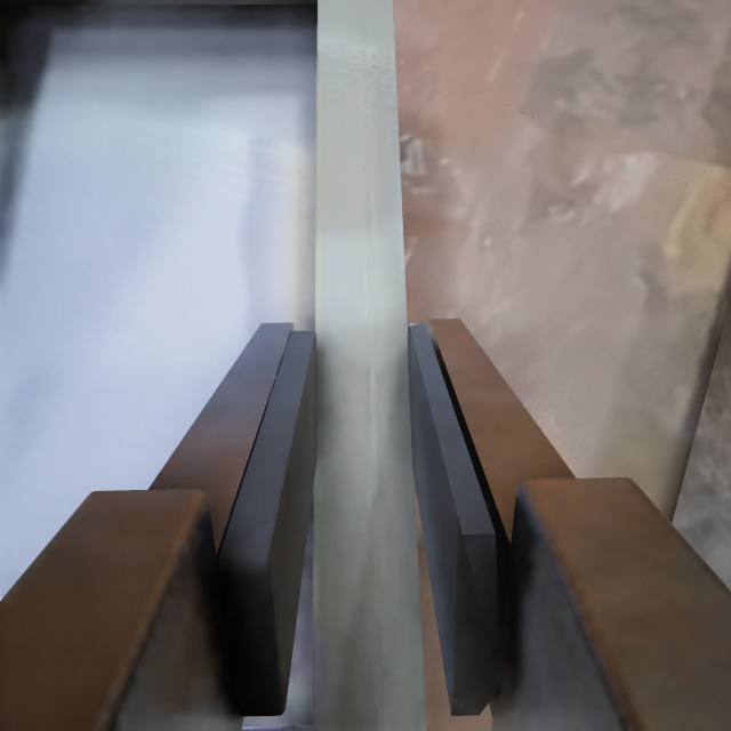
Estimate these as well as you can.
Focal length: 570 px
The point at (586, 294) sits 12.6 cm from the camera.
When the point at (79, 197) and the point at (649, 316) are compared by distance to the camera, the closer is the point at (79, 197).
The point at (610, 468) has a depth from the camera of 11.4 cm.
